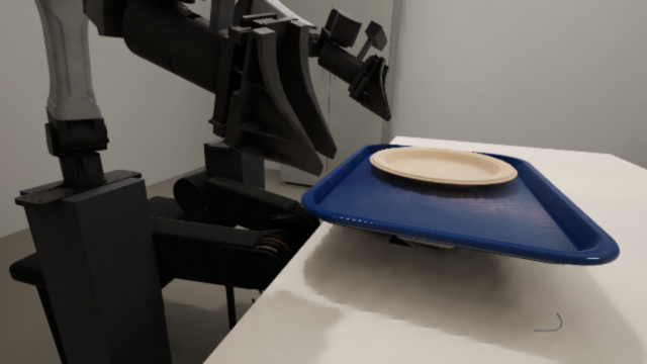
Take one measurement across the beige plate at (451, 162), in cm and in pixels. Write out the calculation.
Actual size: about 21.2 cm
Opposite edges: (370, 160), (516, 174)
Apparent size = sqrt((516 - 370)^2 + (174 - 160)^2) = 147 px
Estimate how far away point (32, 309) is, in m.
1.321
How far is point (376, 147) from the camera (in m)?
0.675
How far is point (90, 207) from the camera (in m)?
0.556
